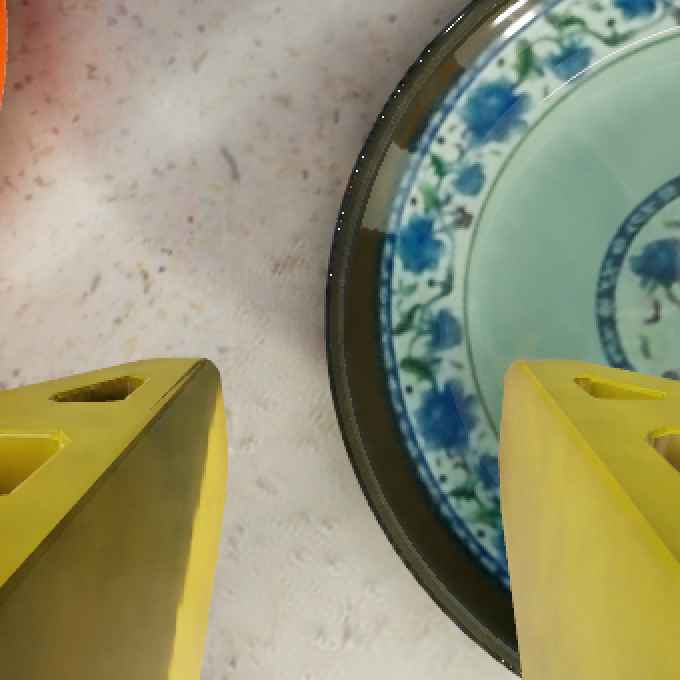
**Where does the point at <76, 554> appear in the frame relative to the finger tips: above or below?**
below

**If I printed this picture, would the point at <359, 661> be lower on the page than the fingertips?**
yes

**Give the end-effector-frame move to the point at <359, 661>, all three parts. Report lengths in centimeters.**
0.3 centimetres left, then 11.1 centimetres down, then 5.4 centimetres forward

